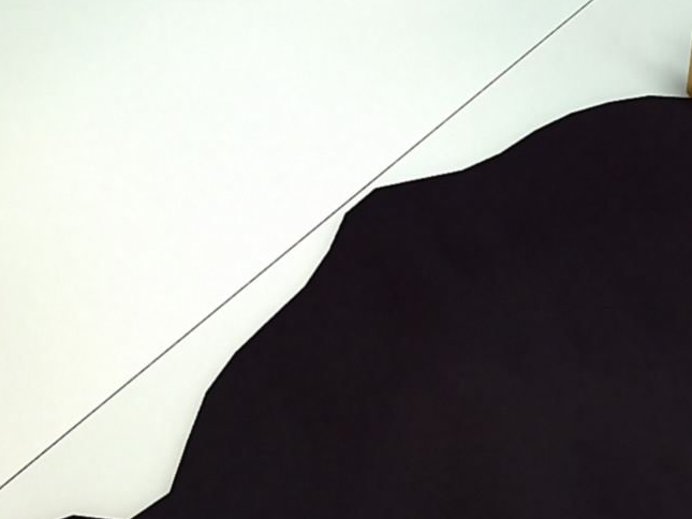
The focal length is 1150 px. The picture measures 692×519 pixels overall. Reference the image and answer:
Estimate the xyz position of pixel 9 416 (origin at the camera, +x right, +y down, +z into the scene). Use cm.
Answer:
(-9.3, 4.4, 31.5)

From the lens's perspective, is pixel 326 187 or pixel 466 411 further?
pixel 326 187

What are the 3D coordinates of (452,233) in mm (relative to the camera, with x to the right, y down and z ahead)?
(32, -8, 350)

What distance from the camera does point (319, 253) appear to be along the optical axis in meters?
0.35

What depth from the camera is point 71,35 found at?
379mm

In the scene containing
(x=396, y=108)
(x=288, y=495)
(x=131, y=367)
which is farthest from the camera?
(x=396, y=108)

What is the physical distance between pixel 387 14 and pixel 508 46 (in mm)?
42

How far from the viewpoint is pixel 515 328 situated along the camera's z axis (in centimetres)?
32.1

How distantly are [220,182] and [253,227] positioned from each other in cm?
1.9

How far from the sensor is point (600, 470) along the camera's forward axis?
30.2 centimetres

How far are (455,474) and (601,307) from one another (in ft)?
0.23

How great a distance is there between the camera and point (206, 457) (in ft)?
1.02

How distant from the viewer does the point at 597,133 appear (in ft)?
1.23

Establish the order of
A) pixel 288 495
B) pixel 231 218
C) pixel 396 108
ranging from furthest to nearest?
pixel 396 108 → pixel 231 218 → pixel 288 495

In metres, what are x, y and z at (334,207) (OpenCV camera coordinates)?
(-0.004, -0.016, 0.356)

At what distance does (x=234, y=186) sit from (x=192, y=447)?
8.7cm

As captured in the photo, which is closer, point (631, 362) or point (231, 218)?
point (631, 362)

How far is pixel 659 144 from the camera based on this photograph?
0.37 m

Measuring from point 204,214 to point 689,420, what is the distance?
0.501 feet

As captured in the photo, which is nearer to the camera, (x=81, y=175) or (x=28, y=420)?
(x=28, y=420)

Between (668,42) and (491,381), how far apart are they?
15.6 cm

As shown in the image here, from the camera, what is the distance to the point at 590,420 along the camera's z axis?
0.31 metres

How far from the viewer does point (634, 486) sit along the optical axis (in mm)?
299
